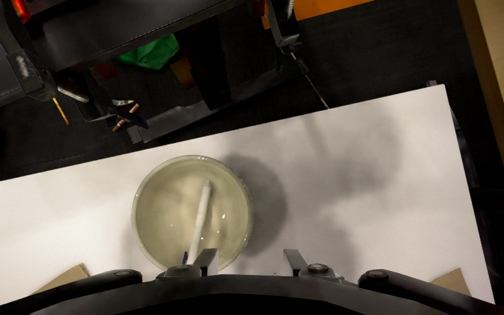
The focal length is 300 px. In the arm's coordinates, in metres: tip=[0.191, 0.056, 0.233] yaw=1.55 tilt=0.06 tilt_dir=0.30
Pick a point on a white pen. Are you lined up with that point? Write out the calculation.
White pen: pixel (195, 241)
Going straight down, the gripper lands at: (248, 211)
Gap right in the picture ≈ -0.057 m
Gap up in the picture ≈ -0.032 m
Picture right, in the arm's axes = (cos(yaw), sin(yaw)) = (cos(1.55), sin(1.55)) = (0.021, 1.000)
Picture up, in the arm's axes = (-sin(yaw), cos(yaw)) = (-1.000, 0.021)
Move = gap right × picture right + gap up × picture up = -0.057 × (0.021, 1.000) + (-0.032) × (-1.000, 0.021) = (0.031, -0.058) m
New position = tip + move = (0.191, 0.056) + (0.031, -0.058) = (0.222, -0.002) m
Distance to move = √(0.031² + (-0.058)²) = 0.066 m
Lined up (within 0.02 m)? 0.066 ≥ 0.02, so no
